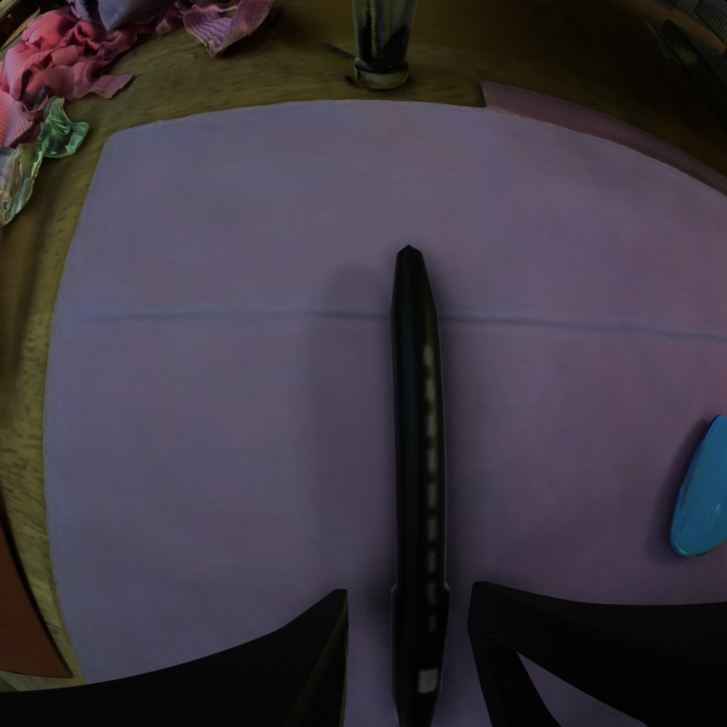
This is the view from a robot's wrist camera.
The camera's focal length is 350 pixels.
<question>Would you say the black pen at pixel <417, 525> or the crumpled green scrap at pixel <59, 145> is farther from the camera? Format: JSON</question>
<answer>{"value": "crumpled green scrap"}</answer>
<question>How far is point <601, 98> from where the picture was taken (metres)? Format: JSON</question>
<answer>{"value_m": 0.102}</answer>
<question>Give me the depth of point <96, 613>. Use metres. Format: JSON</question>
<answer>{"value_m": 0.070}</answer>
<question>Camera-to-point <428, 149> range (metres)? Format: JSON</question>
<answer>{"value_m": 0.090}</answer>
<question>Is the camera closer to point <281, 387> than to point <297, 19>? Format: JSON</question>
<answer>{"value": true}</answer>
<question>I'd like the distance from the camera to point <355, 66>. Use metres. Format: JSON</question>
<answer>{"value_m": 0.090}</answer>
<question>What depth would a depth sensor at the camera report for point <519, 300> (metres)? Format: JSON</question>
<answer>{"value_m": 0.084}</answer>
